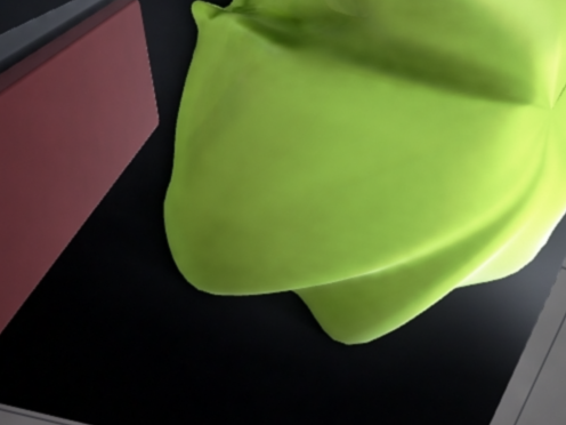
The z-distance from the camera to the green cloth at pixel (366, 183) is 330mm.
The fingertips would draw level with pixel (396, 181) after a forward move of 165mm.
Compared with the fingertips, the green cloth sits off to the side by 5mm left.
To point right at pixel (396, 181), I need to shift 9mm right and 108mm down.
